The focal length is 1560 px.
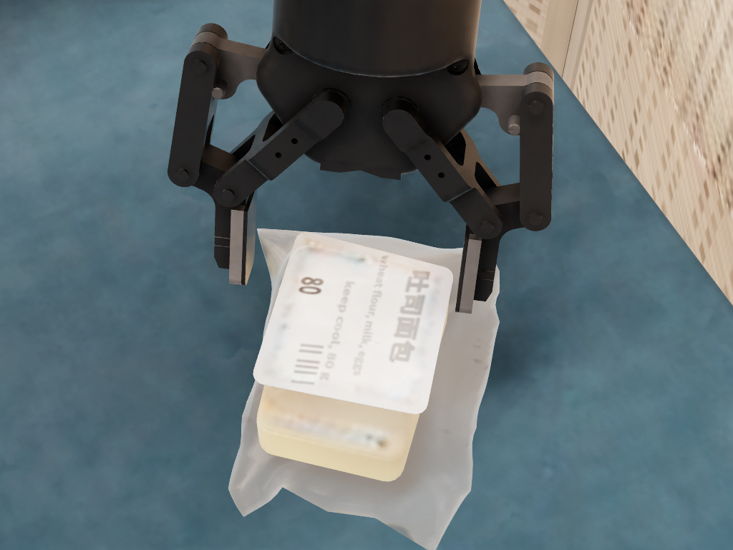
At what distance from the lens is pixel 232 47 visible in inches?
22.79

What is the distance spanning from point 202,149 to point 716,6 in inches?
14.67

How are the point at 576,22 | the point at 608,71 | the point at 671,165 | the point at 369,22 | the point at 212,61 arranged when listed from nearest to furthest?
the point at 369,22
the point at 212,61
the point at 671,165
the point at 608,71
the point at 576,22

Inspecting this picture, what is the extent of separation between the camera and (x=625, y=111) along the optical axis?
1.086 meters

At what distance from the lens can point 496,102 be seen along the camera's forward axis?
575 mm

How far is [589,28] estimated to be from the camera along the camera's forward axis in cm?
119.7

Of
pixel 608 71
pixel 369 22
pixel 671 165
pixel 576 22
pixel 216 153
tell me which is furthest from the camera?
pixel 576 22

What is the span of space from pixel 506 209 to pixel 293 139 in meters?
0.086

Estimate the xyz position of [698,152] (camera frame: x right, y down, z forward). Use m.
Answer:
(0.193, -0.071, 0.903)

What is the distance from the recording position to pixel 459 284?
0.614 metres

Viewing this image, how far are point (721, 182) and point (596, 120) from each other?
33.6 cm

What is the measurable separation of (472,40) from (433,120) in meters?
0.036

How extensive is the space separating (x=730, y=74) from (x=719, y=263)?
11.1 centimetres

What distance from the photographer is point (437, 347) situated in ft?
2.048

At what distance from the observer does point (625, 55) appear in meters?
1.078

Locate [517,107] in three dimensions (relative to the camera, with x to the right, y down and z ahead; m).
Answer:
(0.056, -0.062, 0.575)

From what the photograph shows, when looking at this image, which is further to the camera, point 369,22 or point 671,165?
point 671,165

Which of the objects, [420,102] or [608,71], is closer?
[420,102]

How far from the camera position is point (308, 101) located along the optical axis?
57.6 centimetres

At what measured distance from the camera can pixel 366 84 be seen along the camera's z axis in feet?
1.869

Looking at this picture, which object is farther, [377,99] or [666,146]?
[666,146]

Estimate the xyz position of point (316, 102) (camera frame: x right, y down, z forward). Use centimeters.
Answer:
(-1.8, -6.3, 56.8)

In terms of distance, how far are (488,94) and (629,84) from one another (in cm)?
51.9
